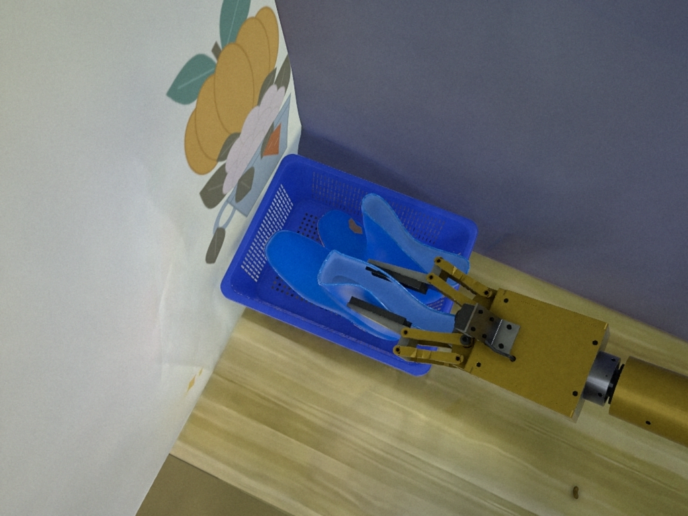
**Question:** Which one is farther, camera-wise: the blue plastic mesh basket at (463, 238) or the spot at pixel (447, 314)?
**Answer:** The blue plastic mesh basket at (463, 238) sits farther back.

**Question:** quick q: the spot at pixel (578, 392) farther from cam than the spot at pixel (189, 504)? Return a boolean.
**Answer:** false

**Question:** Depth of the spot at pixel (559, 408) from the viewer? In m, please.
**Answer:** Looks like 0.413 m.

